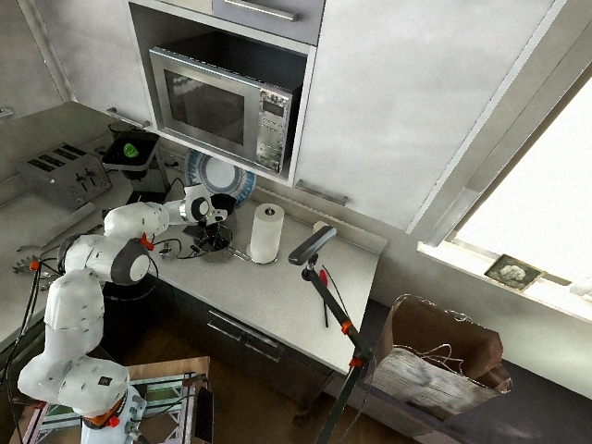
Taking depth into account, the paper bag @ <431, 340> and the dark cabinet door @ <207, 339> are 1.19 m apart.
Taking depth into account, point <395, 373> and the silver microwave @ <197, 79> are 1.36 m apart.
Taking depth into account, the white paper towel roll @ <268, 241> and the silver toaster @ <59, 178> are 0.99 m apart.
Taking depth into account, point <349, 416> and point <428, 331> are 0.87 m apart.
